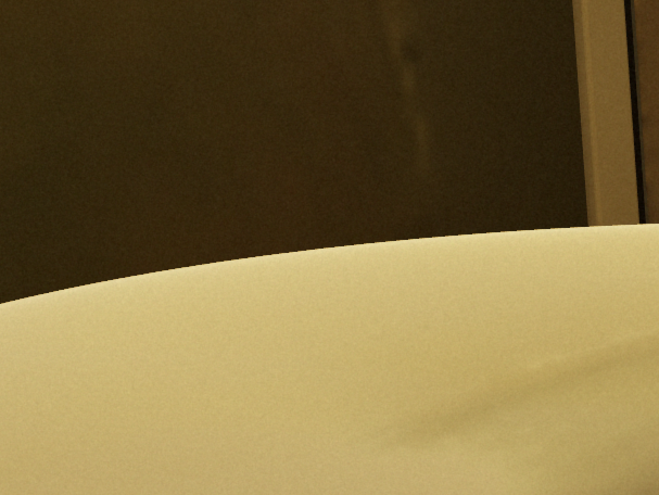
(1) Please report the distance between the lens and point (x=425, y=115). No need to be exact. Don't use digits.
Solution: two hundred eighty-eight centimetres
(2) what's the gap in depth from point (x=429, y=328) to point (x=634, y=188)
No need to be exact. Don't use digits.
Solution: two hundred thirty-eight centimetres
(3) what depth is point (x=306, y=466) at
No need to be exact. Don't use digits.
Solution: sixty-three centimetres
(4) If I drew a straight line from point (x=634, y=188) to point (x=425, y=115), how long would it be? No need to be exact. Don't use digits.
Solution: twenty-seven centimetres
